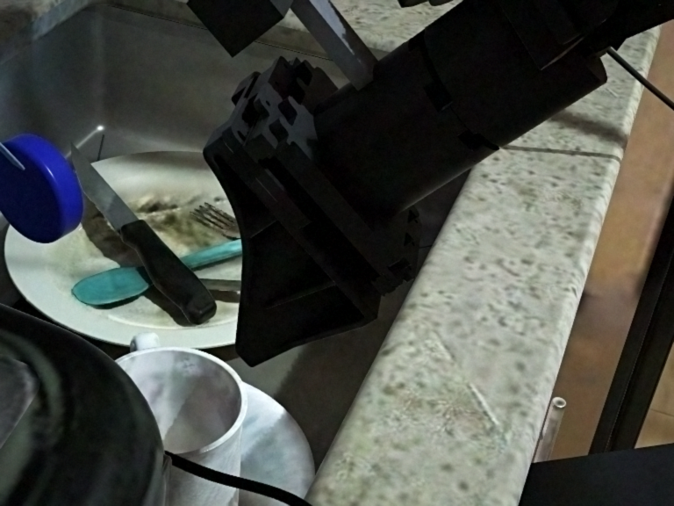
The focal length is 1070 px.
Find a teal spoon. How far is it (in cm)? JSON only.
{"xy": [129, 281], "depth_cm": 84.8}
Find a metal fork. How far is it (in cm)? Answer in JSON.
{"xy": [233, 227], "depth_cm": 93.2}
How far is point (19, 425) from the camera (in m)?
0.259
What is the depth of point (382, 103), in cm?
41.4
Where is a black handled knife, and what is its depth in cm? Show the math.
Pixel: (194, 299)
Edges: (126, 244), (148, 224)
Span in pixels = sqrt((148 - 126)^2 + (244 - 224)^2) = 30 px
Physical span ≈ 2.4 cm
Depth = focal length * physical span / span in pixels = 1070 * 2.4 / 30 = 85.6 cm
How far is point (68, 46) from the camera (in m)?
0.967
